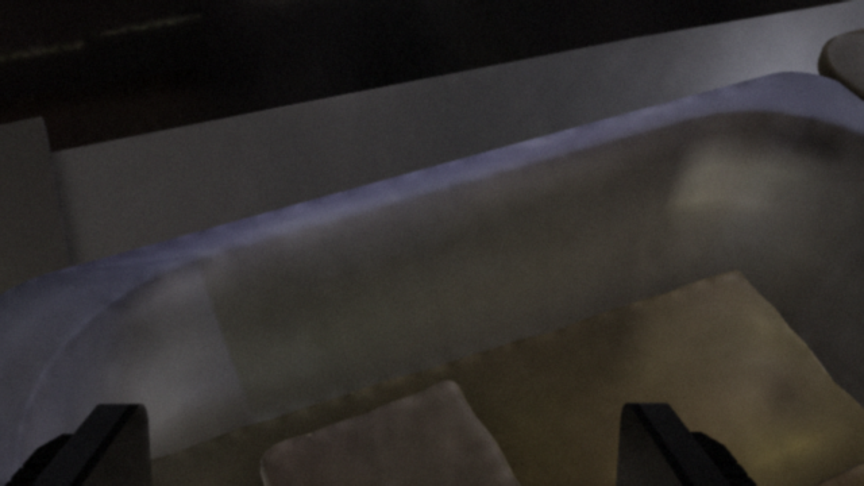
(1) Is the TCP nearer point (157, 346) or point (293, 195)?
Solution: point (157, 346)
(2) point (413, 135) less than 10 cm from the end effector fingertips
(Y/N)
Solution: N
